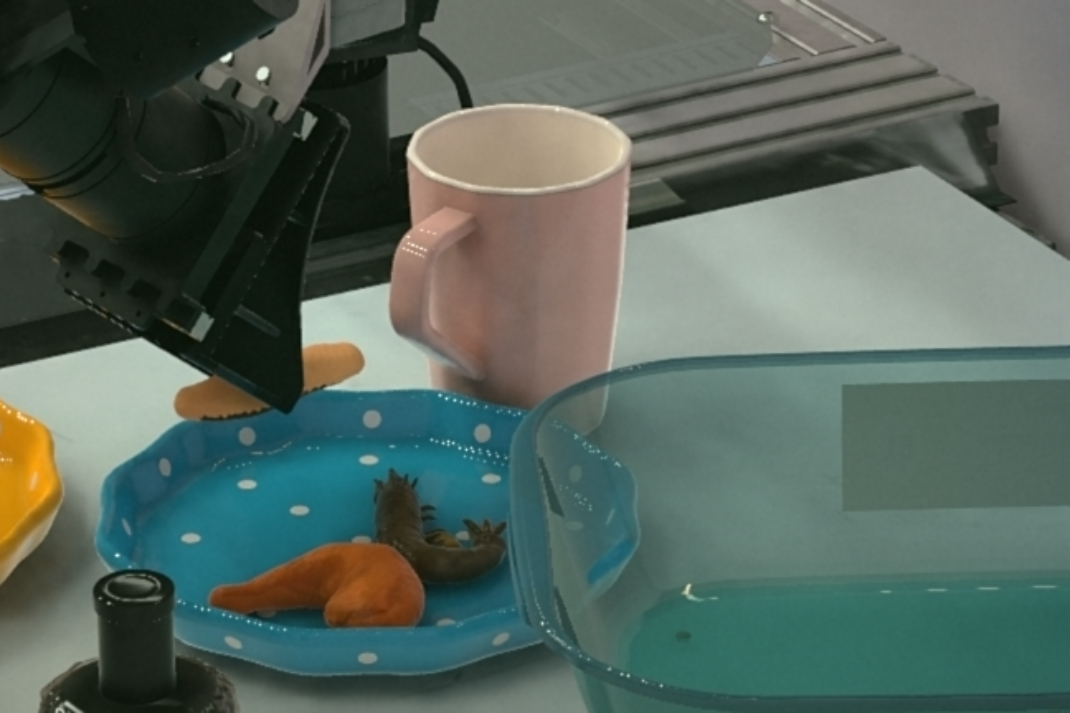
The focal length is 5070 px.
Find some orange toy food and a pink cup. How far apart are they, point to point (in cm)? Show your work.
Orange toy food: pixel (357, 580), depth ≈ 177.7 cm
Pink cup: pixel (497, 182), depth ≈ 195.1 cm
Offset in the image plane ≈ 15.4 cm
Depth offset = 195.1 − 177.7 = 17.4 cm
Distance = √(offset in the image plane² + depth offset²) = √(15.4² + 17.4²) = 23.2 cm
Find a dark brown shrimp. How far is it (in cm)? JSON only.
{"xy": [458, 561], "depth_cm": 180.5}
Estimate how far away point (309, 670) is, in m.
1.75
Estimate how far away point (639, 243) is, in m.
2.10
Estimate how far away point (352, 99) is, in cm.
208.3
